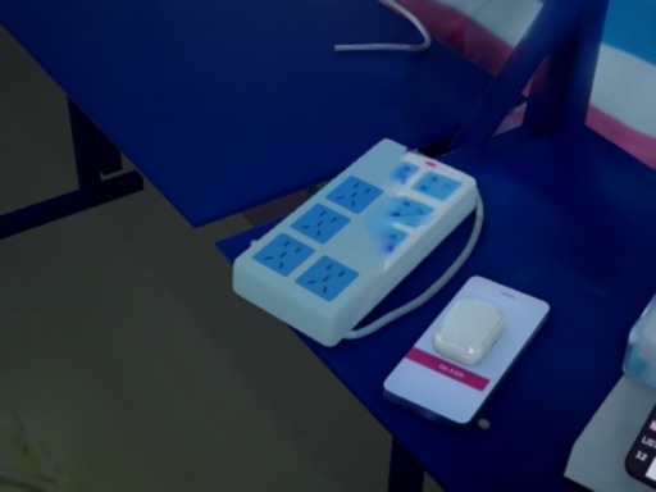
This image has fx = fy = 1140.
I want to know how far the white earbud case @ column 482, row 326 is from the camera. Use cm.
82.2
How far does the surface at column 495, row 385 sit from the white earbud case @ column 482, row 326, in cm?
4.4
I'm wondering how far the cable @ column 350, row 46 is from the surface at column 309, row 221. Use cm.
33.9
Distance from camera to the cable @ column 350, row 46: does it exceed 200 centimeters?
no
The surface at column 367, row 233 is how far from the camera, in cm?
90.4
Please report the distance between the lens and the surface at column 495, row 385. Use cm.
80.5
Which object lies further away from the lens, the surface at column 650, row 163 or the surface at column 309, row 221?
surface at column 650, row 163
Does the camera see the surface at column 611, row 18 from a shorter distance than the surface at column 306, row 205?
no
